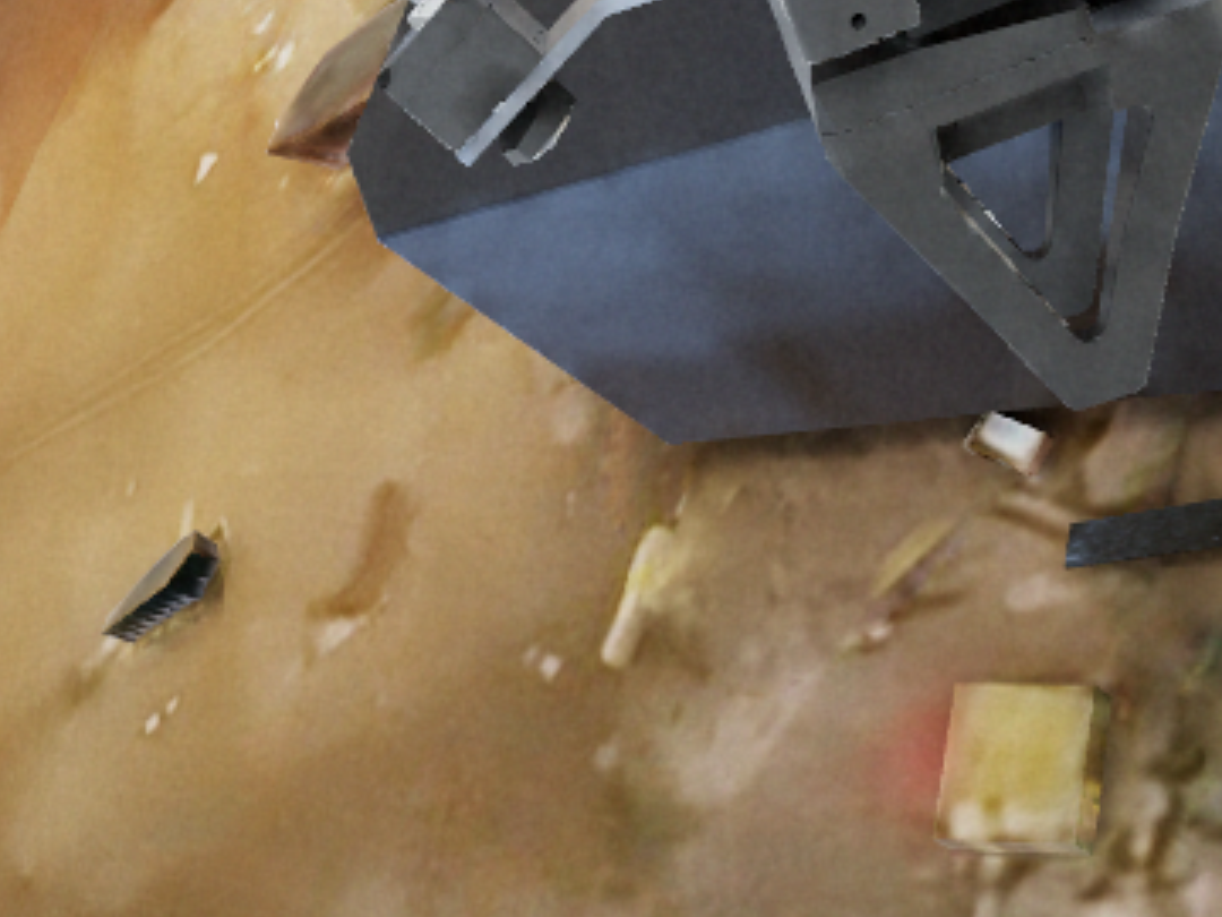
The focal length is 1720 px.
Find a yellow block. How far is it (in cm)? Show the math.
Position in the image: (1057, 745)
Endpoints: (1012, 851), (1032, 686)
Size in the image = sqrt((1032 - 1012)**2 + (851 - 686)**2) = 166 px
Real size ~ 6.7 cm
Distance = focal length * real size / size in the image = 1720 * 6.7 / 166 = 69.4 cm
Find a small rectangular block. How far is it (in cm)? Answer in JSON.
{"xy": [992, 429], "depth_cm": 78.1}
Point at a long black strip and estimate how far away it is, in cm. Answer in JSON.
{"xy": [1196, 531], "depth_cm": 68.2}
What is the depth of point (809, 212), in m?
0.653
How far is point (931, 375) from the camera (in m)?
0.743
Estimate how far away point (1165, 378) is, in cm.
68.2
